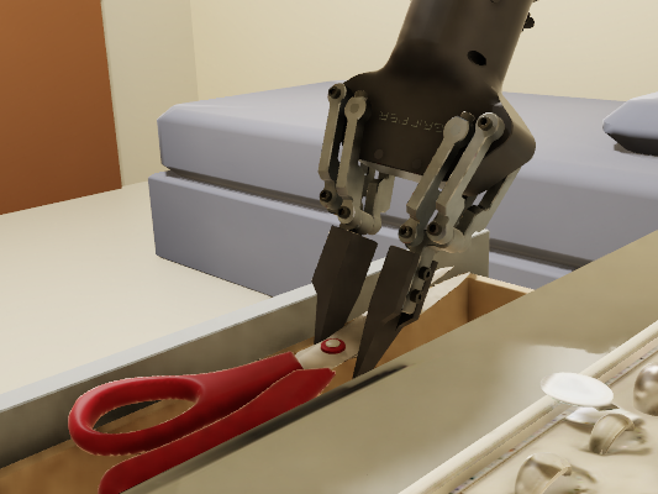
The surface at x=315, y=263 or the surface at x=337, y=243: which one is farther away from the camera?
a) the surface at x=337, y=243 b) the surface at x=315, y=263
b)
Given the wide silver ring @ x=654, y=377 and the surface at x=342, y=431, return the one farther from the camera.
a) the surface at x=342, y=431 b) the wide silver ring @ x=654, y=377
a)
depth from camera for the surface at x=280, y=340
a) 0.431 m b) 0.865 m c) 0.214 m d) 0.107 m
a)
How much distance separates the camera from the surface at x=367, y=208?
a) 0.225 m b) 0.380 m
b)
